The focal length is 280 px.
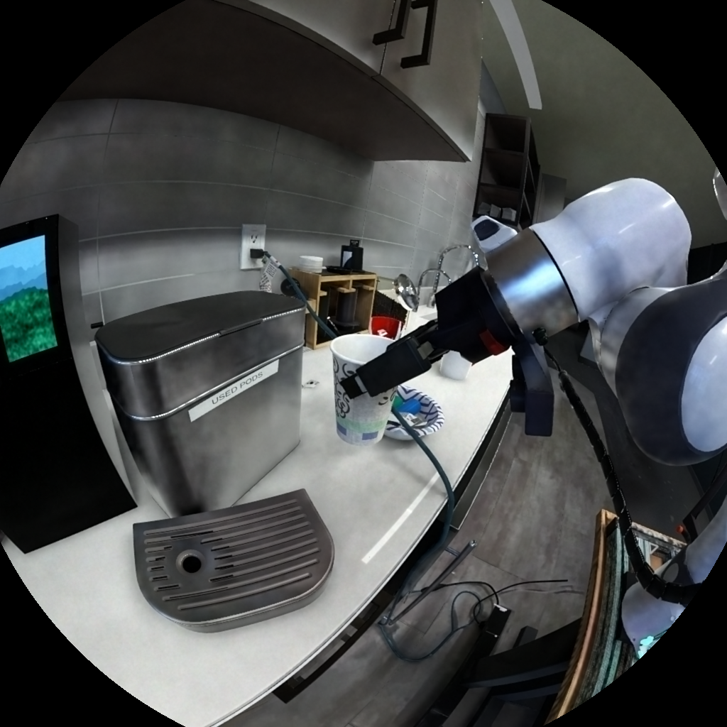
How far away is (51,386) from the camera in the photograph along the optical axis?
13.1 cm

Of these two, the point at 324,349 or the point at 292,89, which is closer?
the point at 292,89

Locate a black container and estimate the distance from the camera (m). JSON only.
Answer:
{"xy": [356, 263], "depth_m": 0.787}

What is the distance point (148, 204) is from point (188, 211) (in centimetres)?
9.3

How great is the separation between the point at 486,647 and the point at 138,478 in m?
1.161

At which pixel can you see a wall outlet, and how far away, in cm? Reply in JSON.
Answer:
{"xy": [253, 233], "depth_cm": 59.2}

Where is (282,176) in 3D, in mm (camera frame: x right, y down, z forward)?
(-208, -479, 582)

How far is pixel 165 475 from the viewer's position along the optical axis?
193 millimetres

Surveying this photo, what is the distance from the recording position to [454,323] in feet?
0.685

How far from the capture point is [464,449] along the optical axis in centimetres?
44.5

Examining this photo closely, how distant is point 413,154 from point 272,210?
45.2 centimetres

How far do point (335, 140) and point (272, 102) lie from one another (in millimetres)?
284

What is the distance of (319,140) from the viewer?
60.5 cm

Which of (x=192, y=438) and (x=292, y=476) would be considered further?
(x=292, y=476)

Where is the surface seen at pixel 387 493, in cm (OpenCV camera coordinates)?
(3.3, 17.4, 34.3)

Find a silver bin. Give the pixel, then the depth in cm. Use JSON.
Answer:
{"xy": [201, 364], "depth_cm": 20.0}

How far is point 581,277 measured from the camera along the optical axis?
0.142 metres

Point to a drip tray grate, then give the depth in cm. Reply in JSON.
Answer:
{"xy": [192, 582], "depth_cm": 15.5}

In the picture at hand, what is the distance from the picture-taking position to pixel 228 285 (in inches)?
23.80

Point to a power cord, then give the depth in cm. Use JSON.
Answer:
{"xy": [449, 490], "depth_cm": 34.3}

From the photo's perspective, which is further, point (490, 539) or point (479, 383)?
point (490, 539)

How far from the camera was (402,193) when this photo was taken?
0.994 m
